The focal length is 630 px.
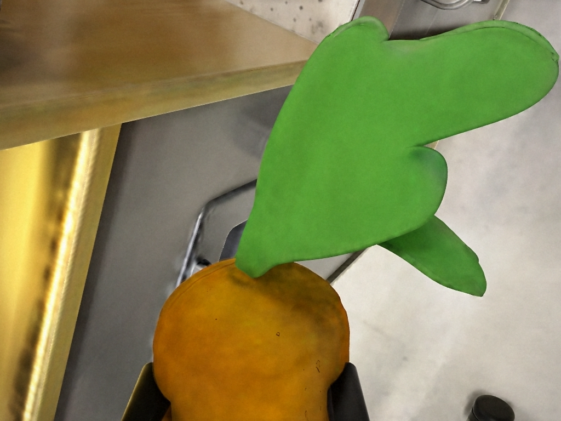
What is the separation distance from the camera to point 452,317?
963 millimetres

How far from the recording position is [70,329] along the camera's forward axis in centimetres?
23.4

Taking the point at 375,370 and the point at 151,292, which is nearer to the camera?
the point at 151,292

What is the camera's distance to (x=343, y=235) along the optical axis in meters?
0.10

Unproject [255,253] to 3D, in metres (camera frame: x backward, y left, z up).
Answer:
(-0.118, 0.005, -0.008)

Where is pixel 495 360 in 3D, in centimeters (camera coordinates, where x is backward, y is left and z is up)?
(-95.1, -32.6, -22.8)

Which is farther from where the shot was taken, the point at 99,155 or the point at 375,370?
the point at 375,370

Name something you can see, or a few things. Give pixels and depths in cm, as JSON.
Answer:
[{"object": "carrot plush toy", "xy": [252, 350], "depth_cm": 11.7}]

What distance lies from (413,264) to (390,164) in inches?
0.69

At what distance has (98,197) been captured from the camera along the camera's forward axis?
0.21 metres

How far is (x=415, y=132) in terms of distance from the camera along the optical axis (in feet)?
0.36

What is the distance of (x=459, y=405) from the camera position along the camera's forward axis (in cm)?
99.9

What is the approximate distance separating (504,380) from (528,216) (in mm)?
262

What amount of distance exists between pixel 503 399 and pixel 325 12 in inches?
31.71

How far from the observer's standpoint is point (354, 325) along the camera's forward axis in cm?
104.6

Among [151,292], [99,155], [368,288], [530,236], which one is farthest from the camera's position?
[368,288]

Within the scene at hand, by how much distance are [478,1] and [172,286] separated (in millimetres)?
524

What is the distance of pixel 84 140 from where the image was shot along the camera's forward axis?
0.630ft
